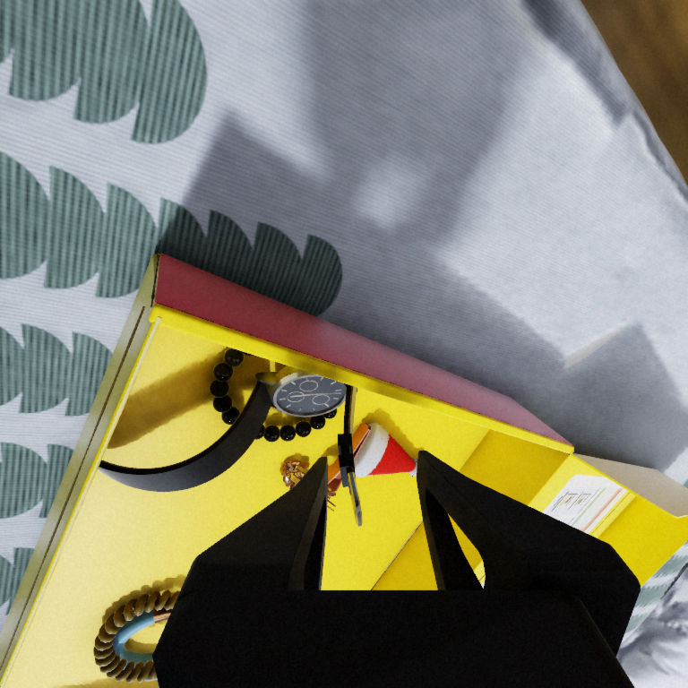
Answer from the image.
[request] Depth of the black strap wristwatch at (308, 397) from the viewer (cm)? Number only.
[reply] 18
[request] Q: distance between point (630, 546) and the black bead bracelet at (230, 361) (cm)? Number only.
[reply] 49
[request] What's the distance between the black strap wristwatch at (308, 397) and the brown coil hair tie at (104, 647) (cm)? Number only.
[reply] 20
[request] Compared with the black bead bracelet at (230, 361), is the brown coil hair tie at (104, 647) farther from the camera?
[reply] yes
[request] Give me the range from the camera to point (562, 481). Measure in cm. Number only.
[reply] 26
[request] Which sits in front relative to the camera, point (630, 546) or point (330, 603)?
[reply] point (330, 603)
[request] Checking: how far is point (231, 415) from my camera right now (cm)? Number only.
[reply] 18
